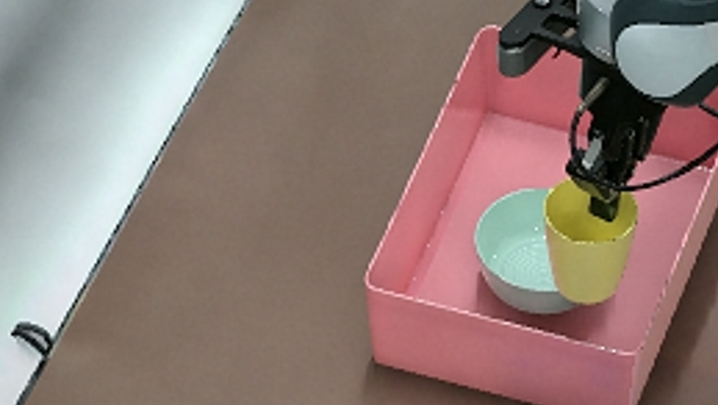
- Range to the yellow cup located at (578, 251)? (Unit: feet) No need to be exact. Digits only.
= 14
- how far apart the yellow cup located at (578, 251) and the spot at (51, 190)
(Unit: feet) No need to be exact. Digits only.
= 2
- What is the distance between the camera and the spot at (292, 109)? (Unit: feet) No need to be exact. Digits only.
= 15
- depth from camera for the spot at (187, 37)
(Unit: feet) No need to be exact. Digits only.
= 15
- What's the distance from my viewpoint to the spot at (614, 242)? (Unit: feet) No need to be exact. Digits only.
= 14
- the camera and the spot at (59, 206) less than 20 feet apart? Yes or no?
= yes
- Please compute the straight-line distance between the spot at (614, 242) and the spot at (59, 206). (Unit: feet) No need to be exact. Digits only.
= 2
